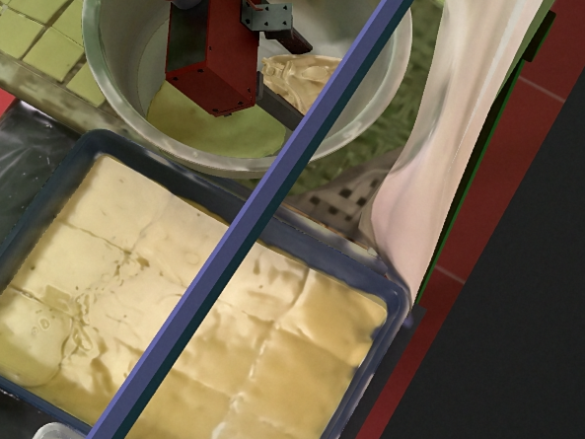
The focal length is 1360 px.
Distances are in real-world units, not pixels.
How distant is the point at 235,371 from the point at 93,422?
0.13m

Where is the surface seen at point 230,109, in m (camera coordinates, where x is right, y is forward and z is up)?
(-0.053, 1.162, 0.094)

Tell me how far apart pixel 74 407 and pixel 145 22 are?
0.39 m

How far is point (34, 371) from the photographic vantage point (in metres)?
1.17

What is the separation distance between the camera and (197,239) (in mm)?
1245

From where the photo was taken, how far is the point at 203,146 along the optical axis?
4.170 feet

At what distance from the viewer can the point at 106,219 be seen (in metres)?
1.24

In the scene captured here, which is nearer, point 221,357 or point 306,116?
point 306,116

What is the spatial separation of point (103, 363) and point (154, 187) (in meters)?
0.18

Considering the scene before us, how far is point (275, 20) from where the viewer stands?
1175 mm

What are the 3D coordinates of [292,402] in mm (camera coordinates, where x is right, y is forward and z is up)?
(0, 1178, -158)

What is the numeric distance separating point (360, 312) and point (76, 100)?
33.8 centimetres

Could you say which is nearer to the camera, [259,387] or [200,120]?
[259,387]

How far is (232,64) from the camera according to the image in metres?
1.14

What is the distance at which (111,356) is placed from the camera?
1181mm

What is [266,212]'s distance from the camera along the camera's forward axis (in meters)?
0.22

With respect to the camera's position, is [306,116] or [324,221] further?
[324,221]
